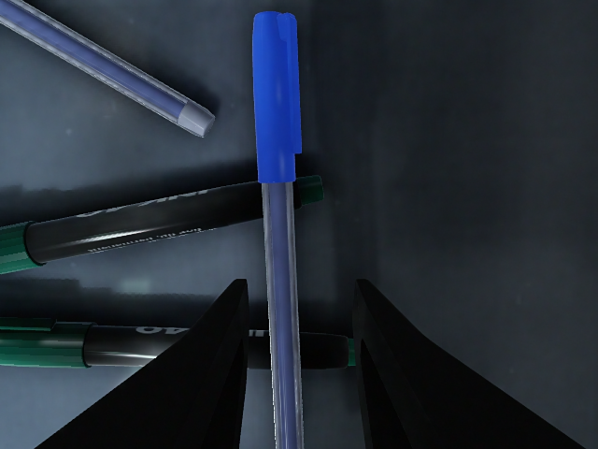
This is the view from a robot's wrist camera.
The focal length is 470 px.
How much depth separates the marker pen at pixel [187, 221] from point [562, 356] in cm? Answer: 2.2 cm
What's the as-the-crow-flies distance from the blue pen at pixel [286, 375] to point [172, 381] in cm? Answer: 7.3 cm
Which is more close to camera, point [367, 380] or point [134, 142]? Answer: point [367, 380]
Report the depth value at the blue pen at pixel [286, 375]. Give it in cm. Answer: 13.6 cm
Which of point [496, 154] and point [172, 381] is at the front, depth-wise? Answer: point [172, 381]
